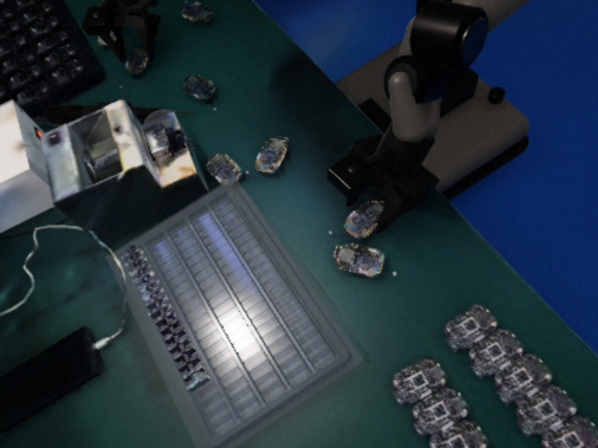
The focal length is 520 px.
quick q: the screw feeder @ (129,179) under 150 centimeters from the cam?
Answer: yes
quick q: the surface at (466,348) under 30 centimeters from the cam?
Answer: no
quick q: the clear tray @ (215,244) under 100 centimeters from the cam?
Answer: yes
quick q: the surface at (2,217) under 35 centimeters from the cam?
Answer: no
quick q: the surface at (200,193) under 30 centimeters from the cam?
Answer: no
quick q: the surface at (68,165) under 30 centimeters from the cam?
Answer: no
